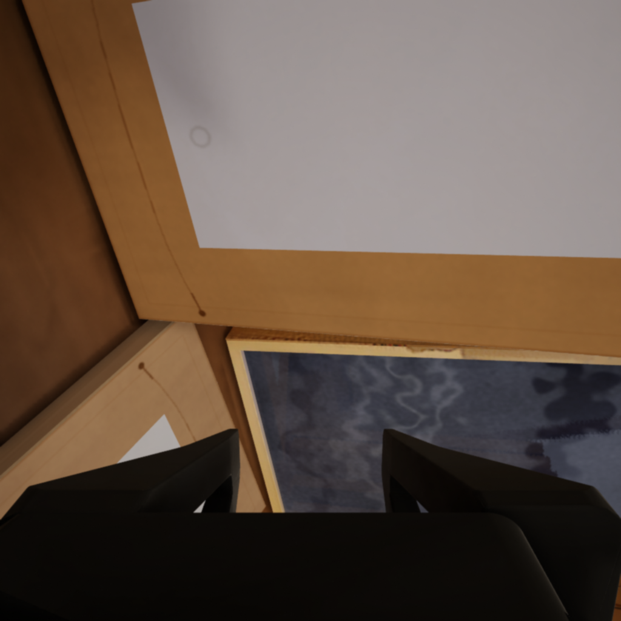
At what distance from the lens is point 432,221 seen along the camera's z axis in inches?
9.49

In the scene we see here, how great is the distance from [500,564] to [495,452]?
0.369 metres

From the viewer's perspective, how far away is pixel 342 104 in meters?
0.227

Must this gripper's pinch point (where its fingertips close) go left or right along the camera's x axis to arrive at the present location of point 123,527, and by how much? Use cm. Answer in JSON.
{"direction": "left", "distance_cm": 2.4}

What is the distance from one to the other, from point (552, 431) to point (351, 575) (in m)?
0.362

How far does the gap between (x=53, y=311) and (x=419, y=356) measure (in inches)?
8.81

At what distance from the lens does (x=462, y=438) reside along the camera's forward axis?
41.0 centimetres

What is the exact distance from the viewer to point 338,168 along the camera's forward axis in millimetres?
242

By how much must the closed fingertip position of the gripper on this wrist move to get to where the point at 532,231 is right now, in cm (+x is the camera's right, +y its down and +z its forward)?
(9.0, -7.1, 7.4)

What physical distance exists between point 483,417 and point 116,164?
287mm

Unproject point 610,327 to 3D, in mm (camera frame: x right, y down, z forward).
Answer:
(128, 7, 240)

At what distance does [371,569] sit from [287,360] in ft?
1.139

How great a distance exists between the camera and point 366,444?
439mm

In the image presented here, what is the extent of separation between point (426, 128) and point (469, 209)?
0.125ft

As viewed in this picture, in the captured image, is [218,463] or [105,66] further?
[105,66]

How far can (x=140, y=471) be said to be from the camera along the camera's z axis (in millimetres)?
92

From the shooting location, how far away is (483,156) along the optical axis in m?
0.219

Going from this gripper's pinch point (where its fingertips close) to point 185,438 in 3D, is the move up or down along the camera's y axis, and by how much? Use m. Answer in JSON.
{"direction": "down", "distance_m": 0.045}

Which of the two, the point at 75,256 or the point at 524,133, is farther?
the point at 75,256

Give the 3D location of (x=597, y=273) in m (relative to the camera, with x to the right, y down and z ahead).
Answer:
(0.117, -0.015, 0.229)

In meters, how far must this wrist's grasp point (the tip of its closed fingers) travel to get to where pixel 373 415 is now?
0.273

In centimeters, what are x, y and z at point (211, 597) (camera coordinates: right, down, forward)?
(-1.1, 3.3, 6.5)

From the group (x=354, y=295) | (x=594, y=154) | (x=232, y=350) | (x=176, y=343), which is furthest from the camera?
(x=232, y=350)

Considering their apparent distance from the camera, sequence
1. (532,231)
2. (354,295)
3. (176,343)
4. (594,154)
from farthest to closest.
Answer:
(176,343), (354,295), (532,231), (594,154)

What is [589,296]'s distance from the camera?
0.236 m

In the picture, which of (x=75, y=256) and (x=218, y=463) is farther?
(x=75, y=256)

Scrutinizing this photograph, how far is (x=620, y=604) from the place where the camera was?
484 mm
